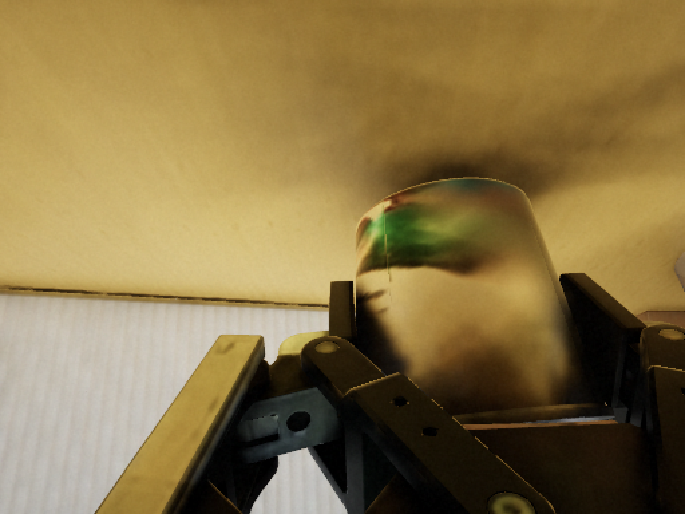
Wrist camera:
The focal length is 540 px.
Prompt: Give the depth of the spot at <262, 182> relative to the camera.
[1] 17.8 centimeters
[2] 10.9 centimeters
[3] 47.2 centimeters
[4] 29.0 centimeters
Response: 1

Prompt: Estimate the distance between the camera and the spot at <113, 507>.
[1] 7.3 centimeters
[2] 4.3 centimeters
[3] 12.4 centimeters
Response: 1

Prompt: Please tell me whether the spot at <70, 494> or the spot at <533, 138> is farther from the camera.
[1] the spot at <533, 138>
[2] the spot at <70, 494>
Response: 2

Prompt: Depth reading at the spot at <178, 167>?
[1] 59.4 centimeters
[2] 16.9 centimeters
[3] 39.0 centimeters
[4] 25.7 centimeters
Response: 2

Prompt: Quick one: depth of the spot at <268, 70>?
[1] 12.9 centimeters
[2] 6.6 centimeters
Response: 1

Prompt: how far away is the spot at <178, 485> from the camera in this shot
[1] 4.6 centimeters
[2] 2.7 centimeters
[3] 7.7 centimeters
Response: 3

